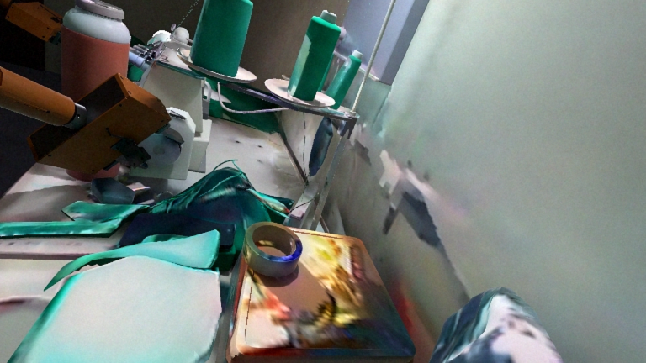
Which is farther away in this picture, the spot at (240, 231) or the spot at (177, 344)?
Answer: the spot at (240, 231)
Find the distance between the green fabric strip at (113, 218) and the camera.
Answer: 47.1 cm
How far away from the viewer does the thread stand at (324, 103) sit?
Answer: 49.5 cm
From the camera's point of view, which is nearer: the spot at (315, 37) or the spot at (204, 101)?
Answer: the spot at (315, 37)
